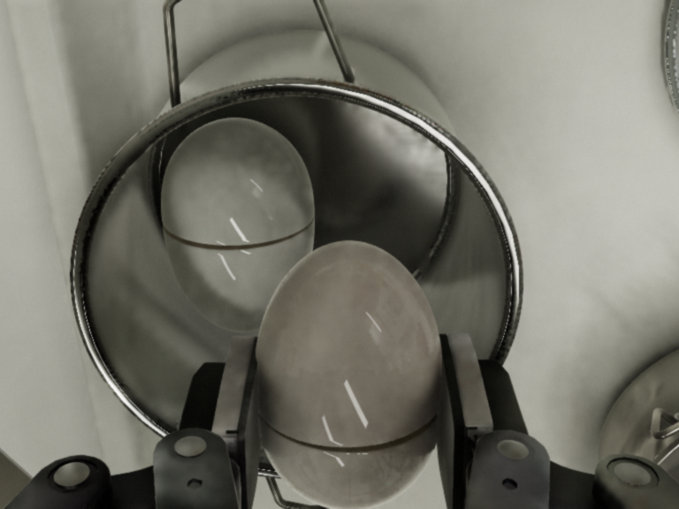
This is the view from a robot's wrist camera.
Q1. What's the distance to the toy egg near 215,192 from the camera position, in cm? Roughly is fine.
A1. Around 20 cm

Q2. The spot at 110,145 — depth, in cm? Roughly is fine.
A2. Around 22 cm

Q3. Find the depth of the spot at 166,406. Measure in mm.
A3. Around 197 mm

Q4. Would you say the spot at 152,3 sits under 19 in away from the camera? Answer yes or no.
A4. Yes

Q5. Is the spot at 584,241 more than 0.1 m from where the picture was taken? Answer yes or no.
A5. Yes

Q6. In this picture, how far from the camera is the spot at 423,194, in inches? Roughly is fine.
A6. Around 10 in

